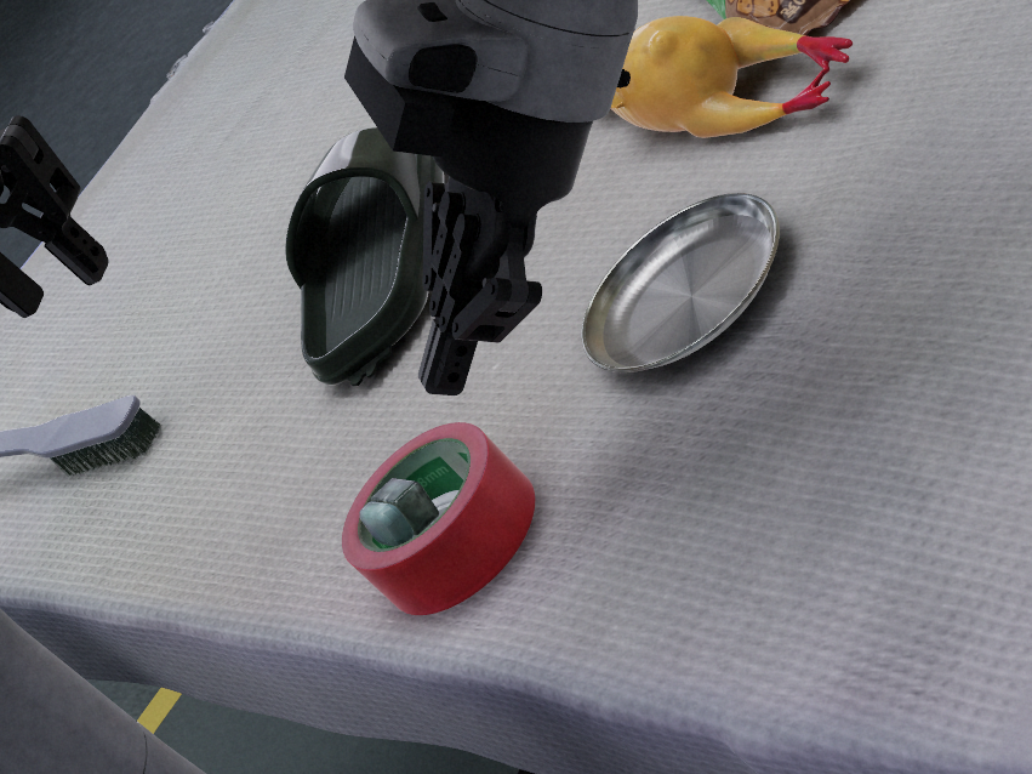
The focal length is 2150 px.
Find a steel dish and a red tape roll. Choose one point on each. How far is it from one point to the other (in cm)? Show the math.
Steel dish: pixel (737, 234), depth ≈ 125.9 cm
Red tape roll: pixel (477, 535), depth ≈ 116.0 cm
Offset in the image plane ≈ 22.1 cm
Depth offset = 125.9 − 116.0 = 9.9 cm
Total distance = √(offset in the image plane² + depth offset²) = √(22.1² + 9.9²) = 24.2 cm
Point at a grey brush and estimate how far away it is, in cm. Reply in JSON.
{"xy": [72, 443], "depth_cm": 155.1}
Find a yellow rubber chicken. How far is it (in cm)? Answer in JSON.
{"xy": [694, 98], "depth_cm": 134.2}
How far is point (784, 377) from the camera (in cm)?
113.8
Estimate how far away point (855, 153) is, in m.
1.249
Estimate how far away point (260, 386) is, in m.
1.506
